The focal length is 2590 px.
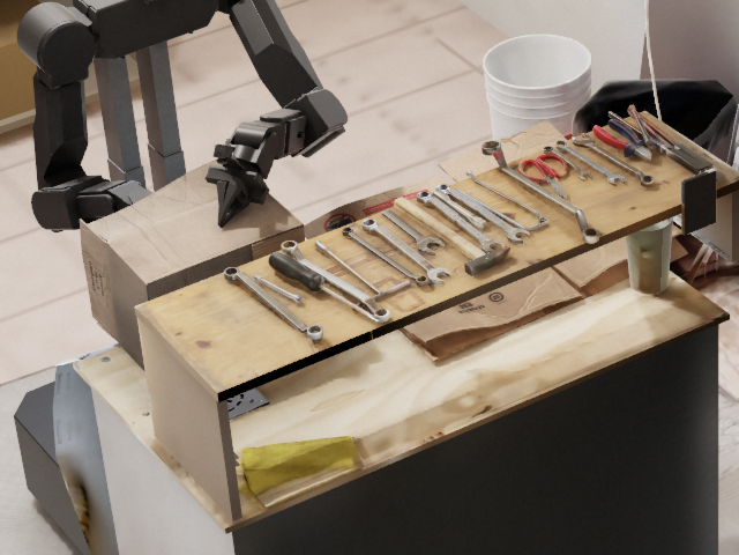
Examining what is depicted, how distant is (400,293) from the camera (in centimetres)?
432.0

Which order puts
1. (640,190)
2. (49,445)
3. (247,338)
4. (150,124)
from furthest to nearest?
(49,445)
(150,124)
(640,190)
(247,338)

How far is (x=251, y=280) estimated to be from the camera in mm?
4349

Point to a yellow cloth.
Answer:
[319, 463]

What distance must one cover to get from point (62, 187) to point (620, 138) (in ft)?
3.645

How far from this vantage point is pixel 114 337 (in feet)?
15.542

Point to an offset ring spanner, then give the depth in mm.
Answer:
(259, 290), 4326 mm

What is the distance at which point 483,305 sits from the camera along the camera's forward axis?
472.0cm

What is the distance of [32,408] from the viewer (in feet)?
19.008

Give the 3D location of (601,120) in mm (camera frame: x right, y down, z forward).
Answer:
(540, -365, 6031)

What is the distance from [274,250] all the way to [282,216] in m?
0.070

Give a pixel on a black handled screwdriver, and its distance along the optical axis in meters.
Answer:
[276,260], 4.376 meters

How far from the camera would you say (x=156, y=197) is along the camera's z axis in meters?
4.730

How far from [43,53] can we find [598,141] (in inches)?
42.10

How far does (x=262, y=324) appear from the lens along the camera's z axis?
4.275 m

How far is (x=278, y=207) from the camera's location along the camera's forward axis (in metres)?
4.662

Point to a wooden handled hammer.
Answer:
(432,224)

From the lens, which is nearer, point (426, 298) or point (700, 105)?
point (426, 298)

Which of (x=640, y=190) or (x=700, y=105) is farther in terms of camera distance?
(x=700, y=105)

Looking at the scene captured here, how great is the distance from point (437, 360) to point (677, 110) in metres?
1.688

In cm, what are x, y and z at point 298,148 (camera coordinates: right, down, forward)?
(-13.2, -24.0, 482.4)
